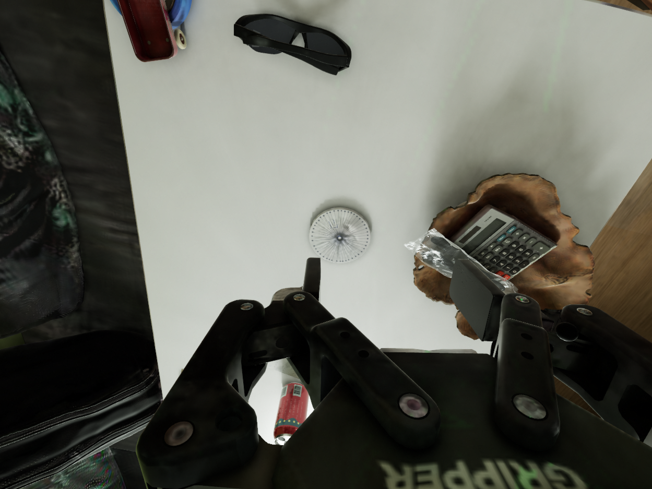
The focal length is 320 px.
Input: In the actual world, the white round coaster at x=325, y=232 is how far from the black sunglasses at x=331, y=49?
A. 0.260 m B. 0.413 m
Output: A
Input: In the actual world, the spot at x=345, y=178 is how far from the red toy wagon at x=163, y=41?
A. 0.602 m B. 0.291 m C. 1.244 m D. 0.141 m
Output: B
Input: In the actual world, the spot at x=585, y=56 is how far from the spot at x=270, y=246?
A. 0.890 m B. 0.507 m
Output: B
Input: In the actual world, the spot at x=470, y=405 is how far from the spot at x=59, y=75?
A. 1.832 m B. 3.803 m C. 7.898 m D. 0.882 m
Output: D
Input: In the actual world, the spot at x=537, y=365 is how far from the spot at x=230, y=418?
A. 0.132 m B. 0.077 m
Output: B
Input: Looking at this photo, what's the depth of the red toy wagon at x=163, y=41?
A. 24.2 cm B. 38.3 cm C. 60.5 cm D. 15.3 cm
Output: B
